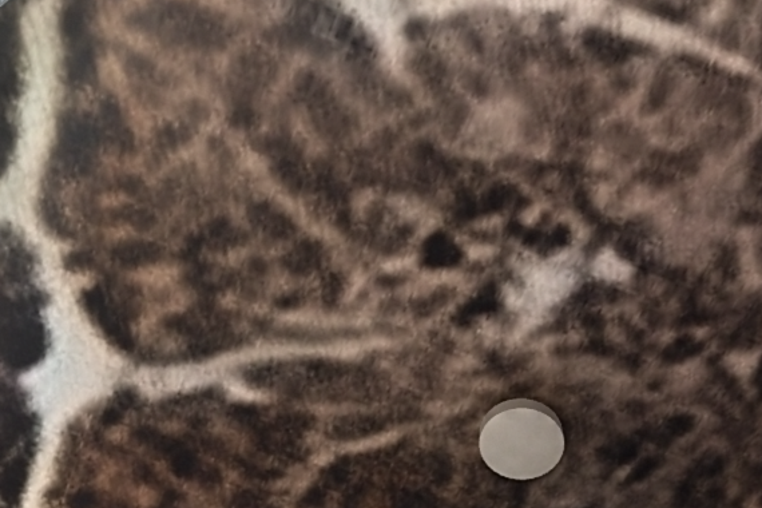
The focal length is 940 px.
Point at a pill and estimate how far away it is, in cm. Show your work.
Location: (510, 440)
Edge pixels: (480, 439), (563, 439)
Span in the image = 563 - 480 = 83 px
Actual span: about 1.2 cm
Depth = focal length * actual span / span in the image = 940 * 1.2 / 83 = 13.6 cm
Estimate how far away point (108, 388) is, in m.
0.14
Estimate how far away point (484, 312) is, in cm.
13.0
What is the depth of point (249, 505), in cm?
14.3
